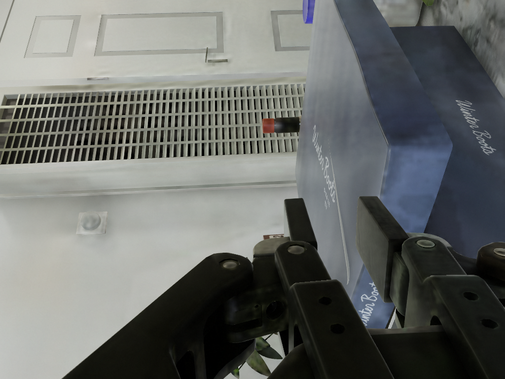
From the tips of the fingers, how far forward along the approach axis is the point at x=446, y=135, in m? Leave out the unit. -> 0.065
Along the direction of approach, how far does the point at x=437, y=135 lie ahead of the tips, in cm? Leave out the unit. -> 6.6
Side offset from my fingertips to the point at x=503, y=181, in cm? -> 14.9 right
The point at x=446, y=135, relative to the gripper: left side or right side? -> right
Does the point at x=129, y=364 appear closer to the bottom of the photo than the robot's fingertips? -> yes
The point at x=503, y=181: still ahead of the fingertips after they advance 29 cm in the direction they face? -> no
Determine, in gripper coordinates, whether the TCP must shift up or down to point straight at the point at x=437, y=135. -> up
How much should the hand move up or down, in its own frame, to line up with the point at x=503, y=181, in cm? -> 3.6 down
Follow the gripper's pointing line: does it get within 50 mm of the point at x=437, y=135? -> no
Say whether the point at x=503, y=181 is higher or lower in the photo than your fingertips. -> higher
